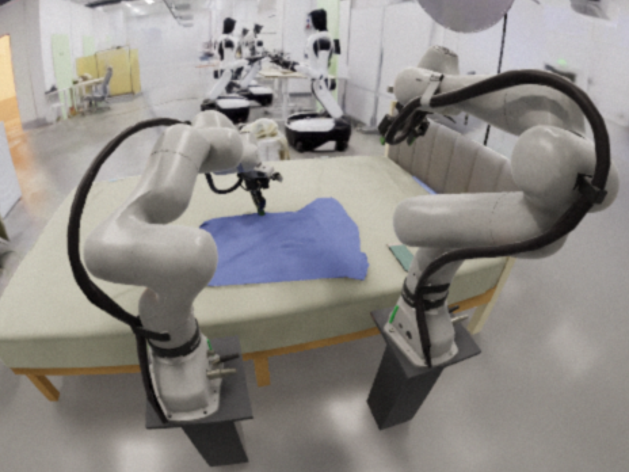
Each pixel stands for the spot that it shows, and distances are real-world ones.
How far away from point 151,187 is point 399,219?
0.473 metres

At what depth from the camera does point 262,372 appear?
3.684 ft

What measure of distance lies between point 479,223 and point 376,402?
0.810m

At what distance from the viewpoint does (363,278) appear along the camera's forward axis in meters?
1.023

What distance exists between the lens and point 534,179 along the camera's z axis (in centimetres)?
33.0

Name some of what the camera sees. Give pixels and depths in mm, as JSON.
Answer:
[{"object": "blue cloth", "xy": [324, 236], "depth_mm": 1224}]

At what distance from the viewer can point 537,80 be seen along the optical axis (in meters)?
0.324

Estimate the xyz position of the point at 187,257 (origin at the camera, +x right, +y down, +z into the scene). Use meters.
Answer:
(-0.193, 0.032, 0.469)

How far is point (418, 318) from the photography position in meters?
0.712

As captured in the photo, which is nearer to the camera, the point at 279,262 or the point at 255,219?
the point at 279,262

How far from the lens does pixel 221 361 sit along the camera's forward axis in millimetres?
680

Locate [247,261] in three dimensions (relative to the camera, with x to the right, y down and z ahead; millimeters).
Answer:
(-226, 84, 1076)

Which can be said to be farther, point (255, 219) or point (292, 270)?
point (255, 219)

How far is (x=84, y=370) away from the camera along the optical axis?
858mm

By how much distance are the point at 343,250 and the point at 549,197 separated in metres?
0.858

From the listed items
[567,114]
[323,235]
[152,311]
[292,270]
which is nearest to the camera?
[567,114]

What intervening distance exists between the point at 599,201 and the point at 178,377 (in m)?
0.764

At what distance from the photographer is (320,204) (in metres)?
1.434
